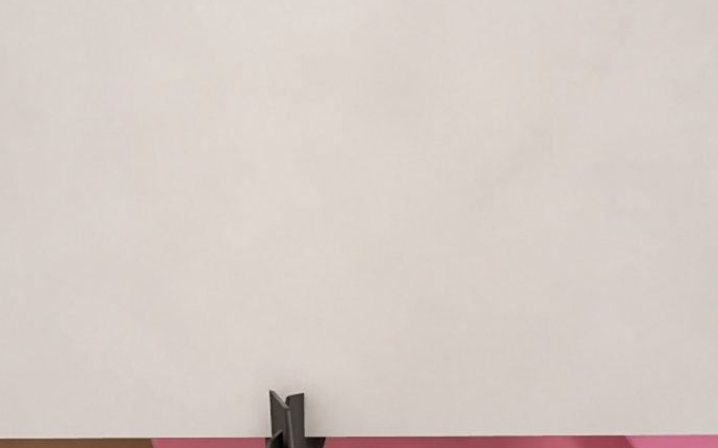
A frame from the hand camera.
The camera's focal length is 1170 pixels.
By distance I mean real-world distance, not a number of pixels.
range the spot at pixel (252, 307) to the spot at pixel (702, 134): 5 cm.
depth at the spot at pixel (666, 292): 11 cm.
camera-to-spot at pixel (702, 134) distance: 11 cm.
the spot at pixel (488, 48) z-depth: 11 cm.
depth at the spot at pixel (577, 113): 11 cm.
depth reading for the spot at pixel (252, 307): 11 cm.
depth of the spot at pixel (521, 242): 11 cm.
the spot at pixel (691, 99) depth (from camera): 11 cm.
